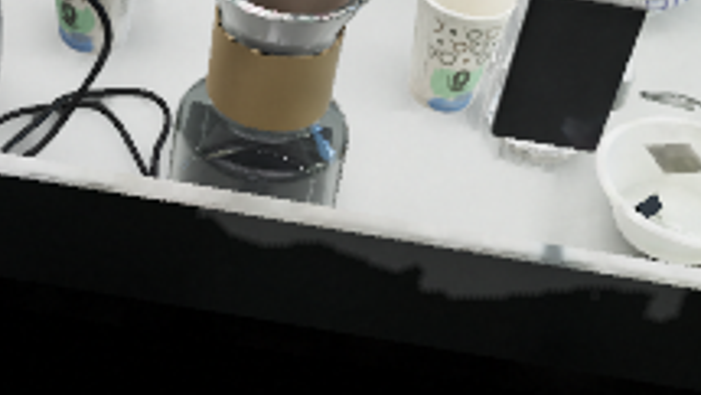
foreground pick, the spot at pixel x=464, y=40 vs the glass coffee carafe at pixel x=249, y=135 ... glass coffee carafe at pixel x=249, y=135
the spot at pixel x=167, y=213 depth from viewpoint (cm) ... 99.6
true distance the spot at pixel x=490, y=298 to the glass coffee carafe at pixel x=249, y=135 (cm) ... 20.5
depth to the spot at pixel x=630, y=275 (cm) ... 100.7
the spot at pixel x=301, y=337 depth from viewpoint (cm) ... 110.5
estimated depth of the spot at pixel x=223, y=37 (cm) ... 97.1
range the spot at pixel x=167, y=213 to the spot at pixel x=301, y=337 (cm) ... 16.9
